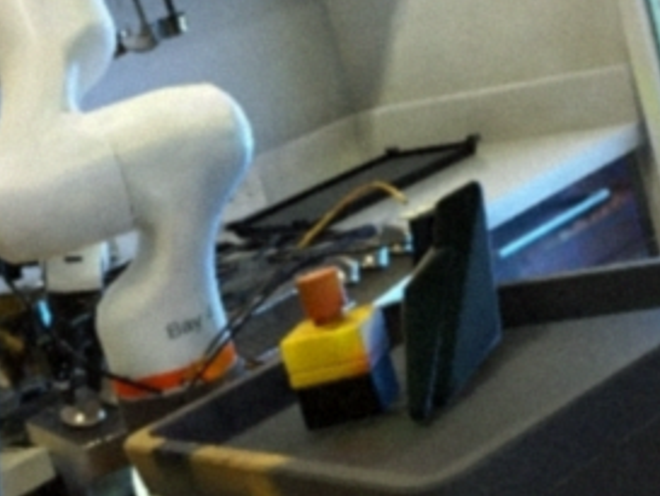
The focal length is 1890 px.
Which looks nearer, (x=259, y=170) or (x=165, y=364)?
(x=165, y=364)

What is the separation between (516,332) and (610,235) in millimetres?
1754

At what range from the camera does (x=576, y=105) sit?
11.240 feet

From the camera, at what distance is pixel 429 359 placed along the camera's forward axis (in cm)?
141.3

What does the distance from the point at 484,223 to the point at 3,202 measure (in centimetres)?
40.2

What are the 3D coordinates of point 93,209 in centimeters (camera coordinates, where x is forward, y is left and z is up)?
(159.8, 20.1, 3.3)

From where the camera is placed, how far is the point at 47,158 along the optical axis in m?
1.590

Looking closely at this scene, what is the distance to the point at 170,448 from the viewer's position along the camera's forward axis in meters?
1.394

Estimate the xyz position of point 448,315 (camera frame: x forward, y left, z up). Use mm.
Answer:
(1454, -91, -52)

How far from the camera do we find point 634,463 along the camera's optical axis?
4.189ft

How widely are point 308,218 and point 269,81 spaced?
1.444 ft

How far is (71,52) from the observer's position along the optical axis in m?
1.637

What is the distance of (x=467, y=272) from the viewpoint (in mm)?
1498

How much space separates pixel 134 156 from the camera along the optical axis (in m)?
1.604

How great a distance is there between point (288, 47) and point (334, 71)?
13.4cm
